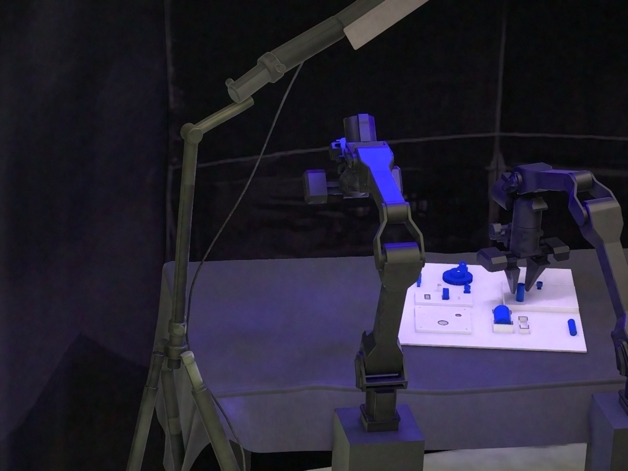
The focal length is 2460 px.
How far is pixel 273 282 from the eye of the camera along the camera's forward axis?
5.067 m

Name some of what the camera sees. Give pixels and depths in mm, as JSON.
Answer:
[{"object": "light stand", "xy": [351, 22], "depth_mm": 4417}]

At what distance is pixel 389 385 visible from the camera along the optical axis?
4.483m

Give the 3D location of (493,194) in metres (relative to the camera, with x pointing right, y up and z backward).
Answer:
(0.363, 0.083, -4.966)

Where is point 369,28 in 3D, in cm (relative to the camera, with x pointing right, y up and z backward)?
(9.9, 37.3, -442.9)

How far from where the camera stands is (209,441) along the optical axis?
453.8 centimetres

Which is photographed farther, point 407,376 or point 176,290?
point 407,376

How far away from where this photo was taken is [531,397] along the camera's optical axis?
470.1 centimetres

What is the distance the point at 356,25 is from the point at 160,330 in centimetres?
98.1

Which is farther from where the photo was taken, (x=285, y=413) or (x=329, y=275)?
(x=329, y=275)

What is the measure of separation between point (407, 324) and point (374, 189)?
57.6cm

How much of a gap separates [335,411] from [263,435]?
14.6 centimetres

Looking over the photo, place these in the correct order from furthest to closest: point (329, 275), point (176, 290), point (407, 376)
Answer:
point (329, 275), point (407, 376), point (176, 290)

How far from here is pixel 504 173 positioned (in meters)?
4.962

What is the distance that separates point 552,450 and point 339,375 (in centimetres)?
143.5

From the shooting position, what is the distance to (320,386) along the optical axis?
4.642m

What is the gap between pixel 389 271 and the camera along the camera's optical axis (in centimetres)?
428.6

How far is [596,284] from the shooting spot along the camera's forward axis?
5.125 metres
